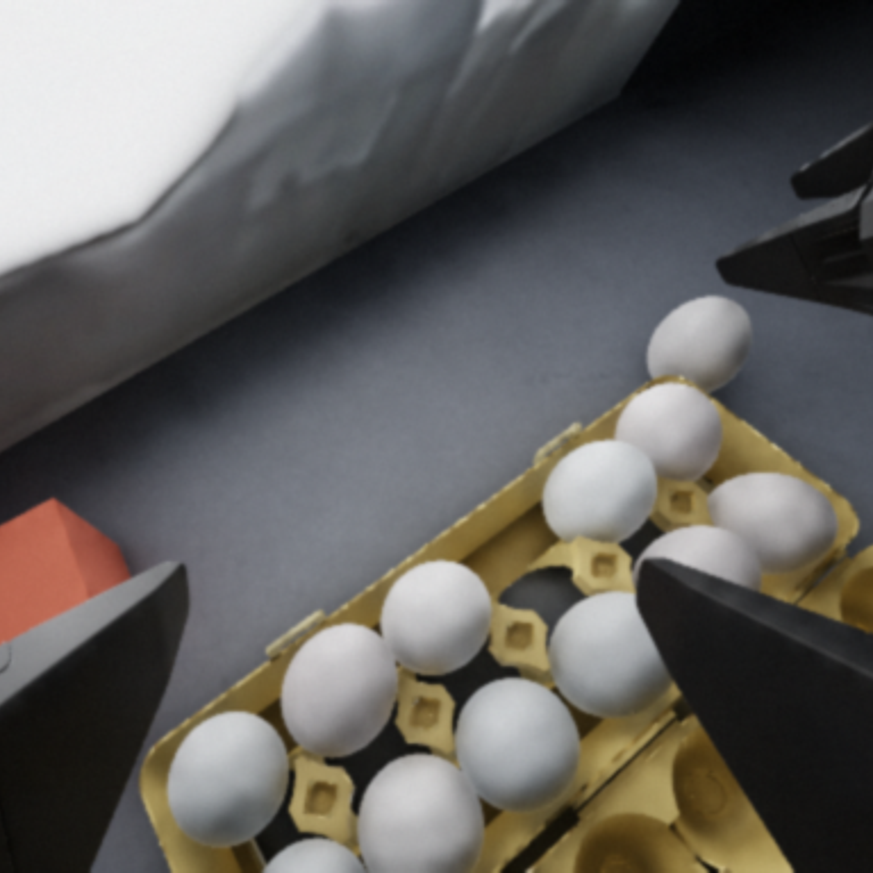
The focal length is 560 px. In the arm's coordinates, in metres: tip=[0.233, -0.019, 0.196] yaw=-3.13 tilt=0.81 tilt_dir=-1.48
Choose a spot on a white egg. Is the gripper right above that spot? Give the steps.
White egg: at (414, 626)
Going straight down, the gripper lands at: (412, 669)
Gap right in the image ≈ 0.001 m
Gap up in the image ≈ 0.011 m
Image right, in the arm's axes = (cos(yaw), sin(yaw)) = (cos(-3.13), sin(-3.13)) = (-1.000, -0.012)
Image up, in the arm's axes = (-sin(yaw), cos(yaw)) = (0.012, -1.000)
Move = gap right × image right + gap up × image up = 0.001 × (-1.000, -0.012) + 0.011 × (0.012, -1.000) = (-0.001, -0.011) m
New position = tip + move = (0.233, -0.019) + (-0.001, -0.011) = (0.232, -0.030) m
Distance to move = √((-0.001)² + (-0.011)²) = 0.011 m
Lined up (within 0.02 m)? 0.011 < 0.02, so yes
